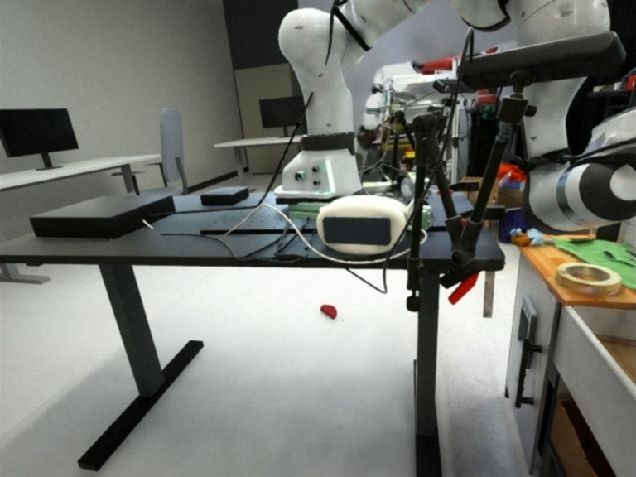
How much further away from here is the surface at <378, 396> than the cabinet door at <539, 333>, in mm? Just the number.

422

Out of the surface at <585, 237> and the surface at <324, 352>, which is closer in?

surface at <585, 237>

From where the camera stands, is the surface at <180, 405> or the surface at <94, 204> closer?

surface at <94, 204>

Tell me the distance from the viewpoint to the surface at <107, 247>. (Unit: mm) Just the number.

821

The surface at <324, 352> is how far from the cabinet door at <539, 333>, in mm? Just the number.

889

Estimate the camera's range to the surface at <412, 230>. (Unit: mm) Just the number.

568

